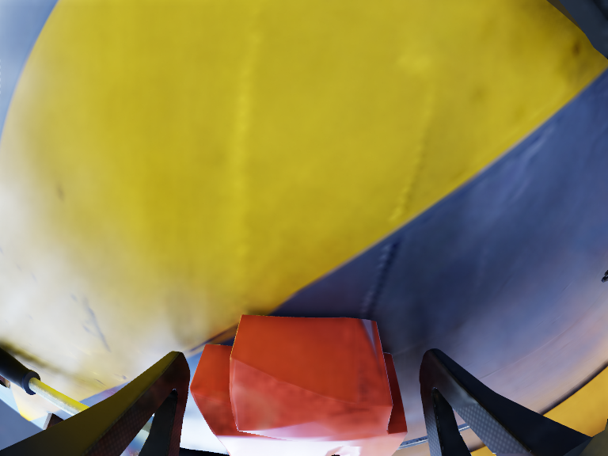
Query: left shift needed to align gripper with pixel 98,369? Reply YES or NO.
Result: YES.
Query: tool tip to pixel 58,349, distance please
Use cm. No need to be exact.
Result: 15 cm.
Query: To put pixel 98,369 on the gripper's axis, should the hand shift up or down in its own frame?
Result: Down.
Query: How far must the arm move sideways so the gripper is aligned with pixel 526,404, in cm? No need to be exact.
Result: Right: 28 cm.
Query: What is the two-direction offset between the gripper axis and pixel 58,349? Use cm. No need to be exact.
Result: Left: 15 cm and down: 3 cm.
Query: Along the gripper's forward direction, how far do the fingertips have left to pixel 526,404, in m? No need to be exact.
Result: 0.03 m.
